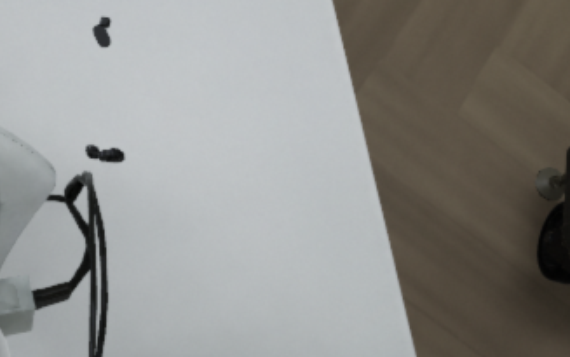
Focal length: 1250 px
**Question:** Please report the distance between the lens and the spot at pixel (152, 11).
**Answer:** 96.9 cm

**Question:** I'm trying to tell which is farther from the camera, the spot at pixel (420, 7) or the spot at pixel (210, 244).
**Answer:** The spot at pixel (420, 7)

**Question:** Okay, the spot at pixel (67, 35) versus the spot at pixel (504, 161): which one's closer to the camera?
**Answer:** The spot at pixel (67, 35)

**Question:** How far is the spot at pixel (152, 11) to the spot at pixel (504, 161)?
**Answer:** 101.0 cm

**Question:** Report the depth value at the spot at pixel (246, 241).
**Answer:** 95.5 cm

